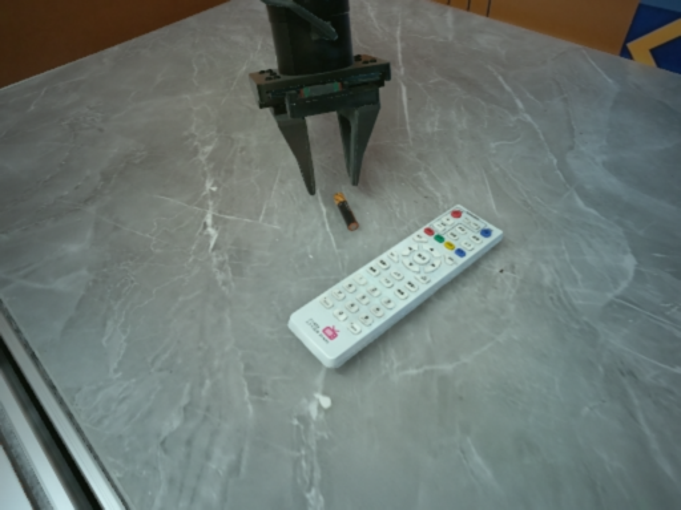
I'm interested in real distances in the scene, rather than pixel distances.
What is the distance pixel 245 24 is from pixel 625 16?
527 millimetres

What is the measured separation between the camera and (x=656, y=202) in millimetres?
417

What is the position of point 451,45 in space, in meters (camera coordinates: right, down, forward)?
(0.151, -0.284, 0.645)

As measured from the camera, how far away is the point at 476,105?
0.54 m

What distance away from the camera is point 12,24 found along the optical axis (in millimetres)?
668

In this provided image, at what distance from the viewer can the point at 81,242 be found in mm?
424

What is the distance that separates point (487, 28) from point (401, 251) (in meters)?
0.48

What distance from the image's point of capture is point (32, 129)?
0.56m

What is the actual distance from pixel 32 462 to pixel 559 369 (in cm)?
34.2

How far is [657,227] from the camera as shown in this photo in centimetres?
39.7

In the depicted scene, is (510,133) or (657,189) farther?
(510,133)

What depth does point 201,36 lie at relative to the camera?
2.346 feet

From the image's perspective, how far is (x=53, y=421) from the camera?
1.077 feet

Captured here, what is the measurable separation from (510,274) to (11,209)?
0.47 metres

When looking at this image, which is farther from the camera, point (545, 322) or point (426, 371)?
point (545, 322)

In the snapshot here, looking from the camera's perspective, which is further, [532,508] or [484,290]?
[484,290]

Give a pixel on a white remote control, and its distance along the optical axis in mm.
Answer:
(350,322), 321 mm

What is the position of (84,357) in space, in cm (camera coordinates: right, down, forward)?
(-18.5, 7.4, 34.2)
